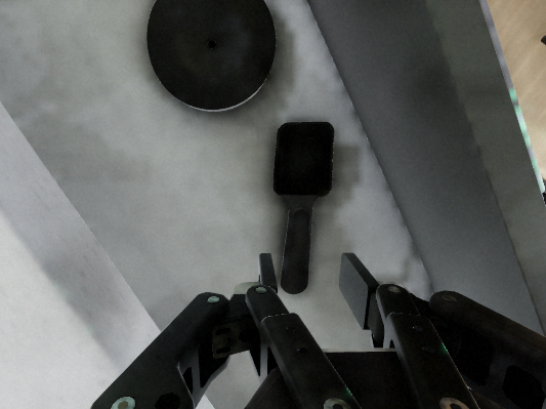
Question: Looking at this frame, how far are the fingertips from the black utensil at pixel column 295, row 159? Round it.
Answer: Distance from the fingertips to the black utensil: 11 centimetres.

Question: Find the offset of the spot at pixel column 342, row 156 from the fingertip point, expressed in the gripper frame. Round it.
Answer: Relative to the jaws and in their own frame, the spot at pixel column 342, row 156 is 5 centimetres right, 5 centimetres up and 10 centimetres forward.

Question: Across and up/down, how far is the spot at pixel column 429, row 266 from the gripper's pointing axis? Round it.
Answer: The alignment correction needed for the spot at pixel column 429, row 266 in gripper coordinates is 12 centimetres right and 4 centimetres down.

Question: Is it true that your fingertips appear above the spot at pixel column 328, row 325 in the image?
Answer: Yes.

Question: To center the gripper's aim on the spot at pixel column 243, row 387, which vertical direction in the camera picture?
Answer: To aim directly at the spot at pixel column 243, row 387, the end effector must shift, in its own camera frame, down.

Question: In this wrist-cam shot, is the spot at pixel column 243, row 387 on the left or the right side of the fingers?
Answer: The side of the gripper that the spot at pixel column 243, row 387 is on is the left.

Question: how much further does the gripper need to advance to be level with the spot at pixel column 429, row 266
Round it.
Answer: Projected onto the approach axis, the distance from the fingertips to the spot at pixel column 429, row 266 comes to 8 centimetres.

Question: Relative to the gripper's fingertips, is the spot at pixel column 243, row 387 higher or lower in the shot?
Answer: The spot at pixel column 243, row 387 is lower in the shot.

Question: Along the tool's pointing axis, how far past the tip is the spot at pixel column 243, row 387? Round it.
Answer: The approach depth from the fingertips to the spot at pixel column 243, row 387 is about 10 centimetres.

